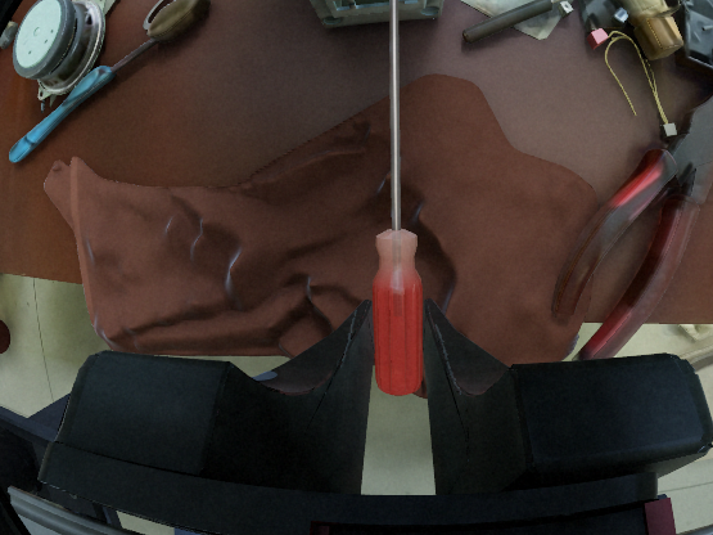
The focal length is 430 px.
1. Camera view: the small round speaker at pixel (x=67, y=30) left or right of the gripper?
Looks like left.
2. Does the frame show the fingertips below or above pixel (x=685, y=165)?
In the frame, the fingertips are below pixel (x=685, y=165).
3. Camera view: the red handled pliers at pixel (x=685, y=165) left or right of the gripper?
Looks like right.
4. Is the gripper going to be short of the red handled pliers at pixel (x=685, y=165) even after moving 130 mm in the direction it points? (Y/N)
N
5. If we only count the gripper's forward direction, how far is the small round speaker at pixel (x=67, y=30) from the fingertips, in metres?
The small round speaker at pixel (x=67, y=30): 0.150 m.
